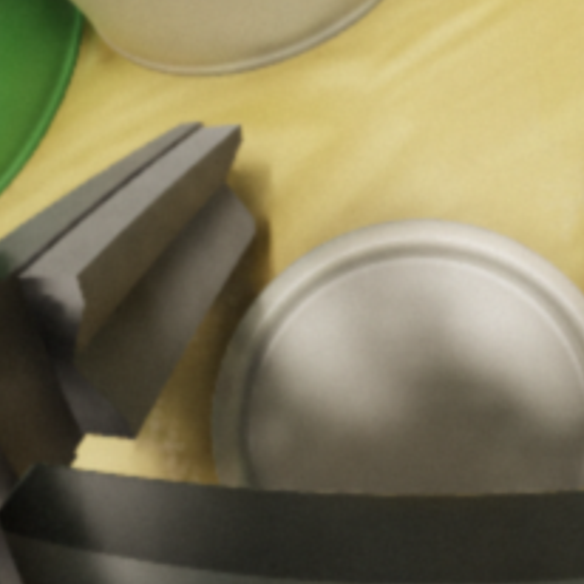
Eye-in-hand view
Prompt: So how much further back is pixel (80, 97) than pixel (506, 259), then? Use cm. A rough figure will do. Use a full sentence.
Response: Compared with pixel (506, 259), pixel (80, 97) is farther from the lens by 4 cm.

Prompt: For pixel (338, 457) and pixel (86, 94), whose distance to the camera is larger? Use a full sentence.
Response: When pixel (338, 457) and pixel (86, 94) are compared by camera distance, the farther is pixel (86, 94).

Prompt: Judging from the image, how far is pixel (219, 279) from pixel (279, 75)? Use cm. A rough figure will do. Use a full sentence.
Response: The vector from pixel (219, 279) to pixel (279, 75) has a length of 7 cm.

